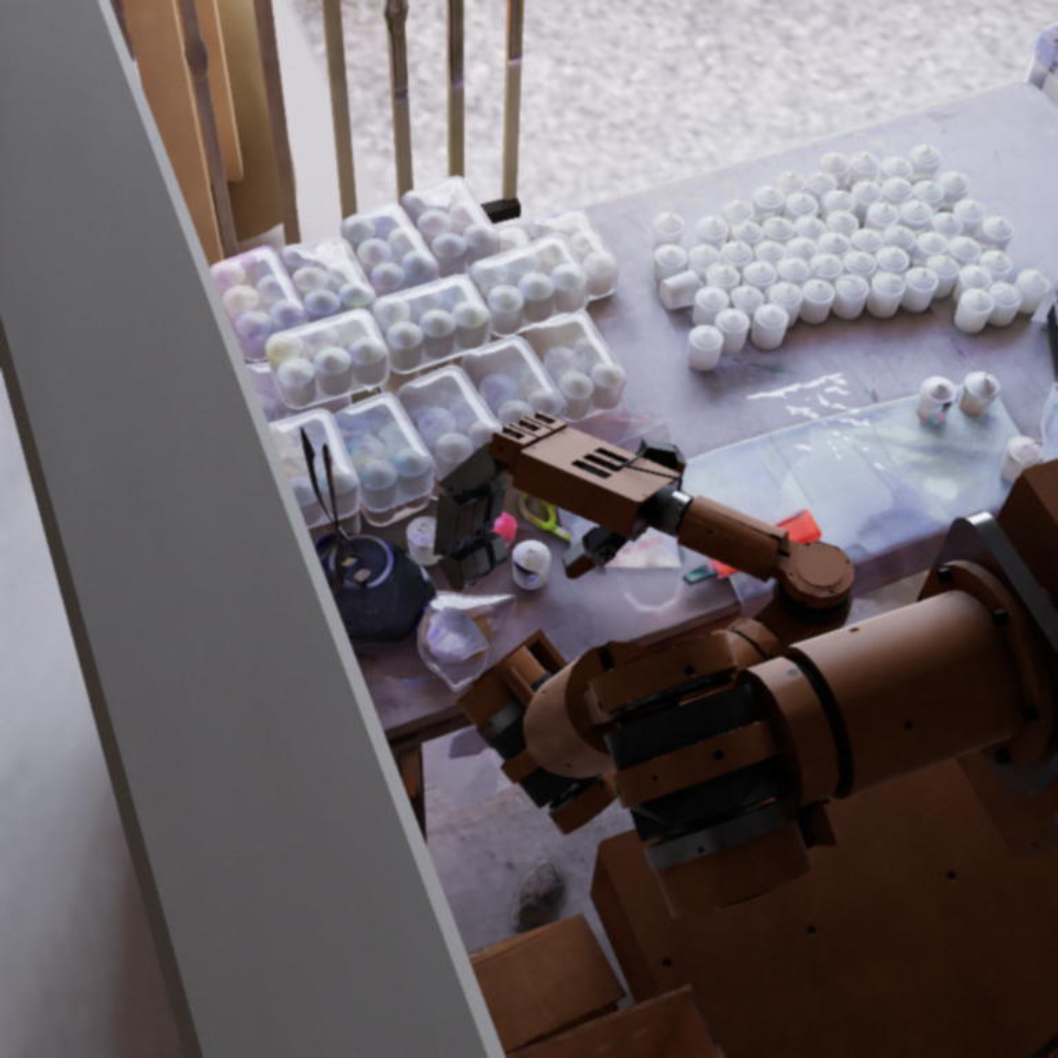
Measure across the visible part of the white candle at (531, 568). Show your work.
True span ≈ 5.1 cm
Endpoints: (531, 540), (531, 589)
Span in pixels = 589 − 540 = 49 px
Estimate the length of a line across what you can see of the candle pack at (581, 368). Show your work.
True span ≈ 11.3 cm
Endpoints: (557, 319), (603, 413)
Span in pixels = √((603 − 557)² + (413 − 319)²) = 105 px
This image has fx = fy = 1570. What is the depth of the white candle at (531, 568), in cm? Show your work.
Depth = focal length × true span / span in pixels = 1570 × 5.1 / 49 = 163.4 cm
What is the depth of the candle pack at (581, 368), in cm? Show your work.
Depth = focal length × true span / span in pixels = 1570 × 11.3 / 105 = 169.0 cm
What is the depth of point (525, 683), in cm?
125.7
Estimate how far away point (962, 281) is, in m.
1.812
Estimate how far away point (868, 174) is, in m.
1.905
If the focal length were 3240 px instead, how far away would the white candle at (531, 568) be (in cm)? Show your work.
Depth = focal length × true span / span in pixels = 3240 × 5.1 / 49 = 337.2 cm
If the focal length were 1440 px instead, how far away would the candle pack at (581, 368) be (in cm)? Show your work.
Depth = focal length × true span / span in pixels = 1440 × 11.3 / 105 = 155.0 cm
